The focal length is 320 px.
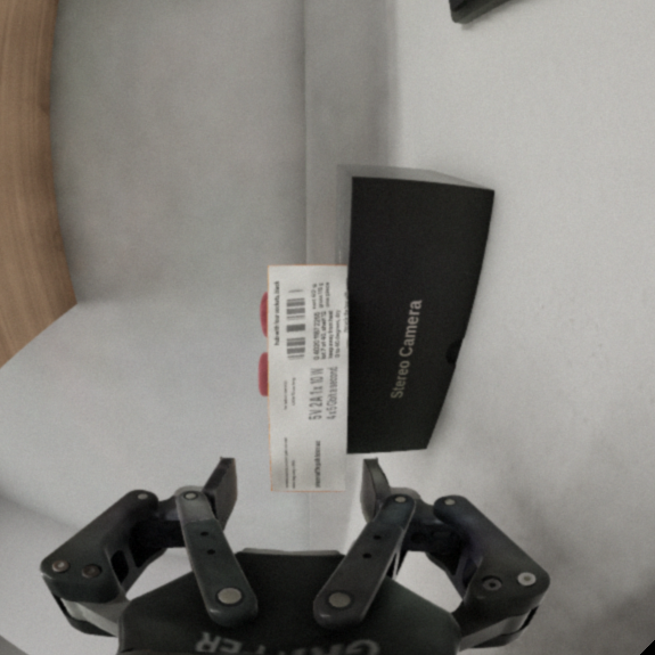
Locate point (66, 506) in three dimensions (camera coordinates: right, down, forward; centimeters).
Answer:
(-94.5, 67.4, 79.0)

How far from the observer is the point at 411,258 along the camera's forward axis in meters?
0.16

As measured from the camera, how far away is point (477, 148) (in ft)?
0.49

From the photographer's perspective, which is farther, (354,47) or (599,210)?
(354,47)

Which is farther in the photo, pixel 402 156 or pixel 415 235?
pixel 402 156

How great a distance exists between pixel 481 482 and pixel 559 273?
11.9 cm

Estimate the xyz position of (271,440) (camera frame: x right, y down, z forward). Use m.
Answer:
(-0.029, 0.061, 0.166)

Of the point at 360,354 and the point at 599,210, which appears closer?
the point at 599,210

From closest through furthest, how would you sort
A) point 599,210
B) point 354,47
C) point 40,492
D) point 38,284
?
point 599,210
point 354,47
point 38,284
point 40,492

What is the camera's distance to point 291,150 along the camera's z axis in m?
0.35

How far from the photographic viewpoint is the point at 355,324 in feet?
0.59

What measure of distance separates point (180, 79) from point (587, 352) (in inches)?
18.53

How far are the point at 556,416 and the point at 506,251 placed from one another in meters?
0.08

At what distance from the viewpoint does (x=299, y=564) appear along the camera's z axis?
7.6cm

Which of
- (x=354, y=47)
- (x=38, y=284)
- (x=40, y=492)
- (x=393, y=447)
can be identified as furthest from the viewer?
(x=40, y=492)

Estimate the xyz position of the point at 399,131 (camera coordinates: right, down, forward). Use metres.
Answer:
(0.080, -0.209, 0.300)

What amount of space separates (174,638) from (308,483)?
12.7cm

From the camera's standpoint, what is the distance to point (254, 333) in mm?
471

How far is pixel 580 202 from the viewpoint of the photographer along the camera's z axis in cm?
8.4

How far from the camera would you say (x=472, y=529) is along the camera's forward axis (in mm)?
84

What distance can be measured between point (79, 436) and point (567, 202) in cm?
90.2

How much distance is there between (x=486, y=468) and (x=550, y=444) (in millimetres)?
56

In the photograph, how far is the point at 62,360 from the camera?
486mm
